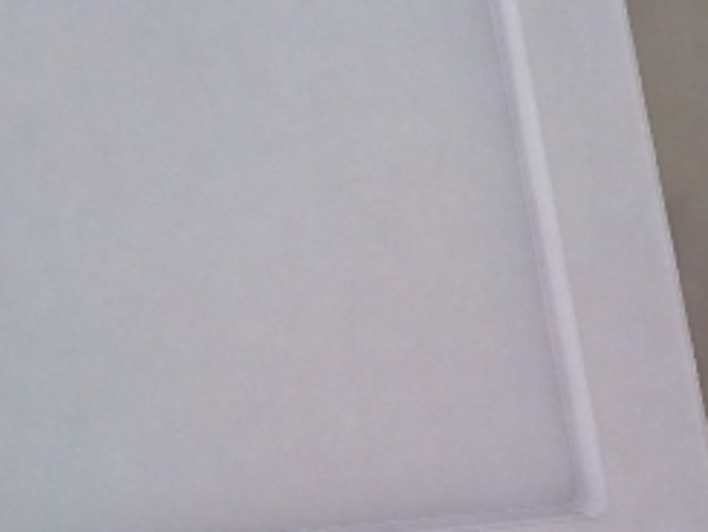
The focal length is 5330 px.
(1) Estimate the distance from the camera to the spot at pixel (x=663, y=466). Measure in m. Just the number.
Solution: 0.863
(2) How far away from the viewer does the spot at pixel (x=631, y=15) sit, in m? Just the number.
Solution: 1.175
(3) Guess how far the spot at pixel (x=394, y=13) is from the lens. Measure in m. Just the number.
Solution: 0.901
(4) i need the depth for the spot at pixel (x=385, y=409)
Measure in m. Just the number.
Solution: 0.867
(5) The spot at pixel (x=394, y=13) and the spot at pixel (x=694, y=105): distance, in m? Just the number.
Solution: 0.274
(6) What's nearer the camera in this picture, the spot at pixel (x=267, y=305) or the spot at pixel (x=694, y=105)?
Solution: spot at pixel (x=267, y=305)
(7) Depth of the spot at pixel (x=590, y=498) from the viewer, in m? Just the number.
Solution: 0.861
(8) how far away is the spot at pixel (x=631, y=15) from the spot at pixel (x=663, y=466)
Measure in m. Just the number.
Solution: 0.325
